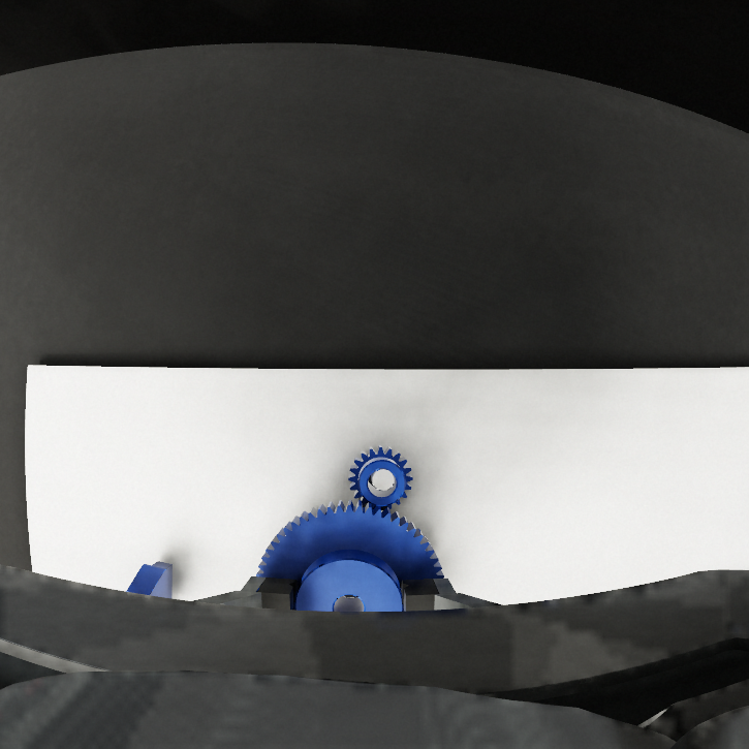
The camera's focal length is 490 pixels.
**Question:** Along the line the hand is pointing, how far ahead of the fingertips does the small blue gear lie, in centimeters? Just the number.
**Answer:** 0.7

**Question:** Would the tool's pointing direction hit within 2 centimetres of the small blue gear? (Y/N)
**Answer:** N

